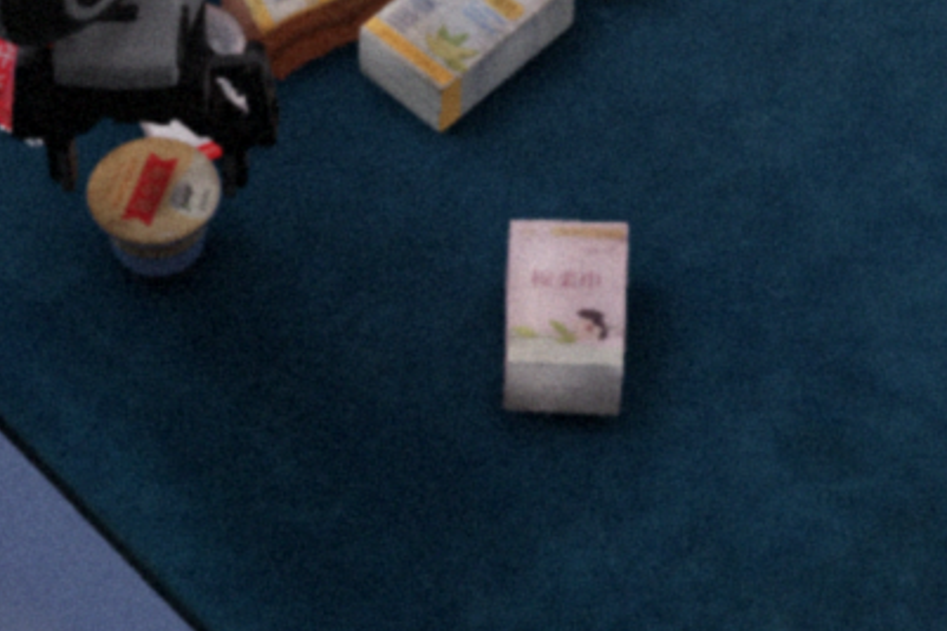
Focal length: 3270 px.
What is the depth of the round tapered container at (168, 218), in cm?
187.5
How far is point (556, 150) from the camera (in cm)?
191.8
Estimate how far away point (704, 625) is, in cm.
175.4
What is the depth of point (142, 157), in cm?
188.0
